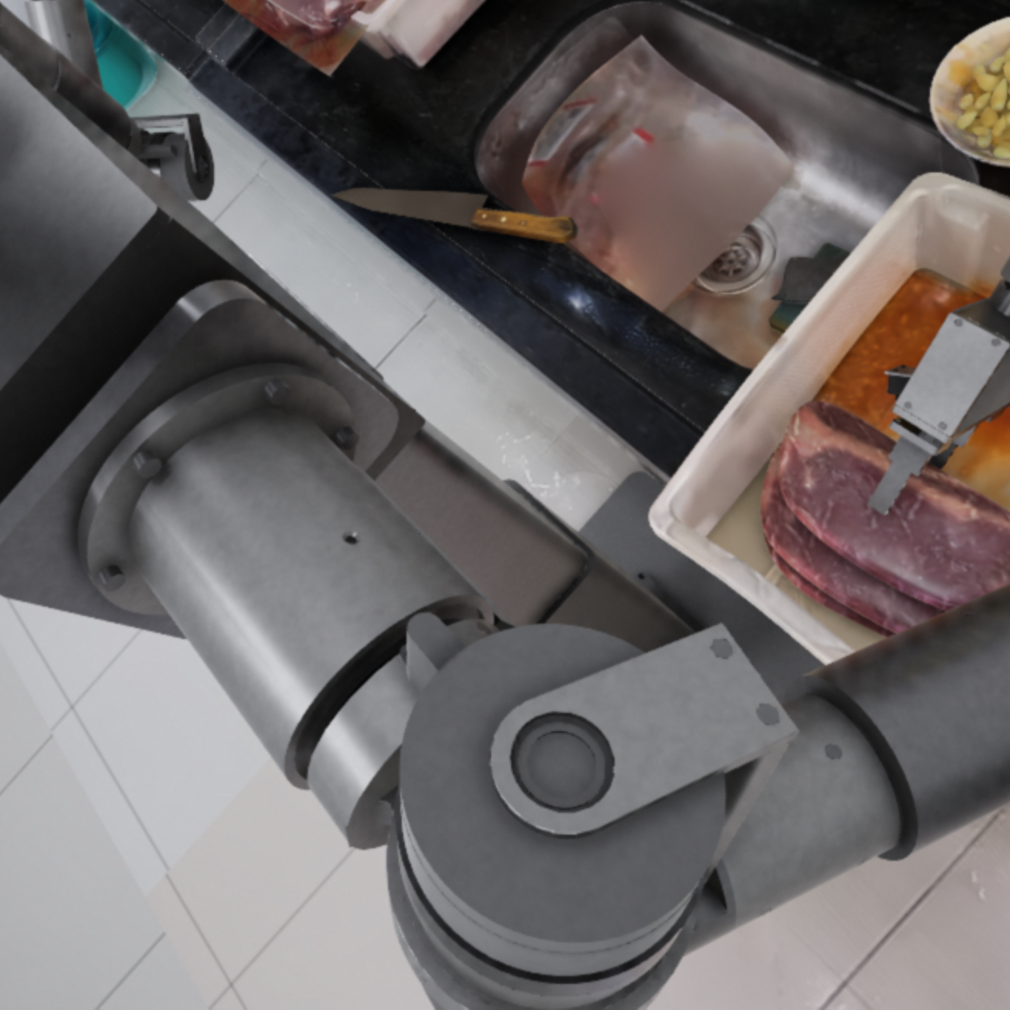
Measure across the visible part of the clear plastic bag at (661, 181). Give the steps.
Actual size ≈ 28.1 cm
Endpoints: (568, 97), (730, 244)
Apparent size = √((730 - 568)² + (244 - 97)²) = 219 px
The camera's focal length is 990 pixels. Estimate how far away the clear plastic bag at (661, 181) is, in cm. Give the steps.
Depth = focal length × actual size / apparent size = 990 × 28.1 / 219 = 127.0 cm
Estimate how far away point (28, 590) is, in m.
0.417
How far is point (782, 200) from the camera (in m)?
1.229
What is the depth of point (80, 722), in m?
2.240
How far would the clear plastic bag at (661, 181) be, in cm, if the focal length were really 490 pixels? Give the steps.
Depth = focal length × actual size / apparent size = 490 × 28.1 / 219 = 62.9 cm
